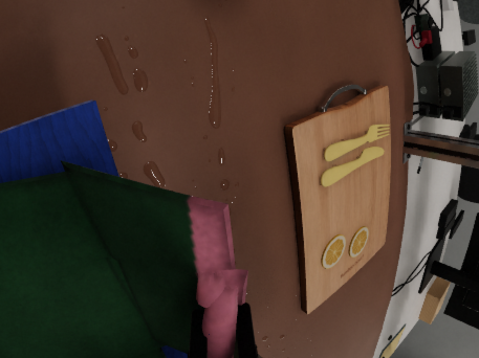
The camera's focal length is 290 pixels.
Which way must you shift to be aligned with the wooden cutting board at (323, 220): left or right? Right.
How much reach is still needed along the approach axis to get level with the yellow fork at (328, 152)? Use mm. 248 mm.
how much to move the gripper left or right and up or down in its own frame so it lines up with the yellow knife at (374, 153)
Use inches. 10.1 in to the right / 1.7 in down.
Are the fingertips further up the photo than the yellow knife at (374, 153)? No.
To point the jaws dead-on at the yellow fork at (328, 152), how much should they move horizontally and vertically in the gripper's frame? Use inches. 5.7 in to the right / 0.7 in down.
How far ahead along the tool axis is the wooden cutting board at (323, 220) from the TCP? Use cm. 24.5 cm.
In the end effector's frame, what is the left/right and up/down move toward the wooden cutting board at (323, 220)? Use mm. 153 mm to the right / 119 mm down.
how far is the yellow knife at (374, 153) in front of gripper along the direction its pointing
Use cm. 30.8 cm.
